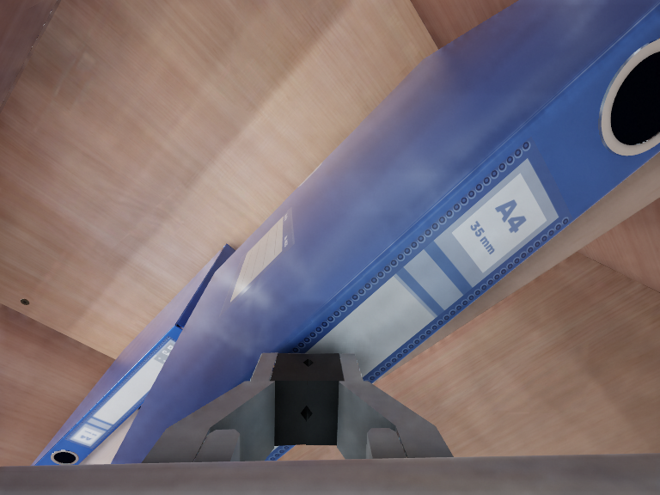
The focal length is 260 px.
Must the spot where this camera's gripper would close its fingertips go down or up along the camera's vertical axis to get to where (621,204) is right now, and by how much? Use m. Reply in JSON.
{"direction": "up", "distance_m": 0.056}

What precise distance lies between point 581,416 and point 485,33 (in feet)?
1.49

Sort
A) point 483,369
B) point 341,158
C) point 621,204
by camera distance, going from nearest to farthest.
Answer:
point 621,204
point 341,158
point 483,369

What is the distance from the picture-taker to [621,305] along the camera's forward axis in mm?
379

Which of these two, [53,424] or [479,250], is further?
[53,424]

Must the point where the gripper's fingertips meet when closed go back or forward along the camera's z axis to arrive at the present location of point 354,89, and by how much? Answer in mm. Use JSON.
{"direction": "forward", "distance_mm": 307}

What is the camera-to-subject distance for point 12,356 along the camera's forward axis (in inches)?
18.64

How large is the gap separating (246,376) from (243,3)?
451 mm

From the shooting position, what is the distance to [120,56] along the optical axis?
1.167 ft

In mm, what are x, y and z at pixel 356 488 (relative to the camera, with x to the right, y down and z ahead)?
(3, 28, 30)

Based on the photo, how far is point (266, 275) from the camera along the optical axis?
14.2 cm

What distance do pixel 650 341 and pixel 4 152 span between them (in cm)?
94.8

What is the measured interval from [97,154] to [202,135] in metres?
0.17

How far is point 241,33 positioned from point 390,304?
1.425ft

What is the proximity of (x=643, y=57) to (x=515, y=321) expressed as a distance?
1.668ft

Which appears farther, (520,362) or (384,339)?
(520,362)

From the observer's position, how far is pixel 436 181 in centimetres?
8.2

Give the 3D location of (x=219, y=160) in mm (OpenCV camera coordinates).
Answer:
(-179, -141, 422)

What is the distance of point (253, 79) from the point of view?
378mm

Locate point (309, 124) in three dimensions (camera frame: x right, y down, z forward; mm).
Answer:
(-32, -193, 409)

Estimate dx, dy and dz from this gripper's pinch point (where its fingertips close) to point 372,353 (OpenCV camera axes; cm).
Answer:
(2.1, -0.5, 0.3)

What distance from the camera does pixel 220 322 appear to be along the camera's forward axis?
0.15m

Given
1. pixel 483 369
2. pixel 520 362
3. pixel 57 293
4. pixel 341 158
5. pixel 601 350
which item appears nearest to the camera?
pixel 341 158

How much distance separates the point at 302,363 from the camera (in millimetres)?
74

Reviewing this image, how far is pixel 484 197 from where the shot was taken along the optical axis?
73 mm

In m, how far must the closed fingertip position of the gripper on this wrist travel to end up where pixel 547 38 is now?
0.14
